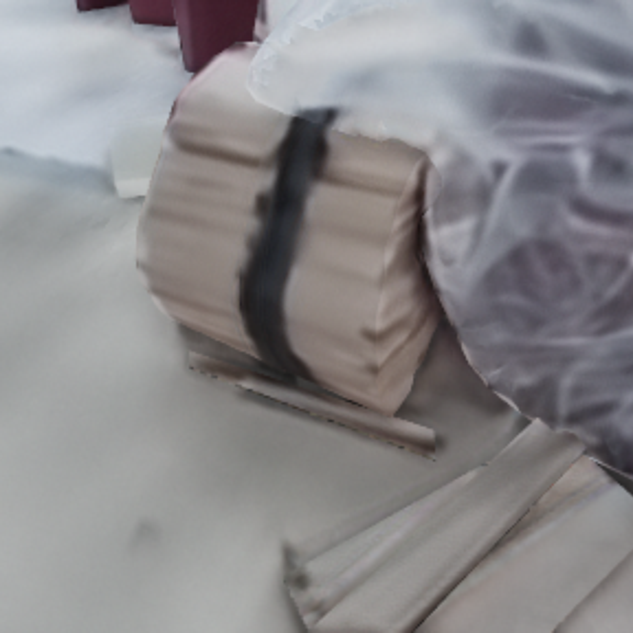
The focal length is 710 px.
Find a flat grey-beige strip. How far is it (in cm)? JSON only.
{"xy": [526, 462], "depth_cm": 41.3}
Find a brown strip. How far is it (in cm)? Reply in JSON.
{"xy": [412, 431], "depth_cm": 46.7}
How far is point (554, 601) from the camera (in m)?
0.364
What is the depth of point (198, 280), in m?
0.487
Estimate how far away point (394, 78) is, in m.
0.414
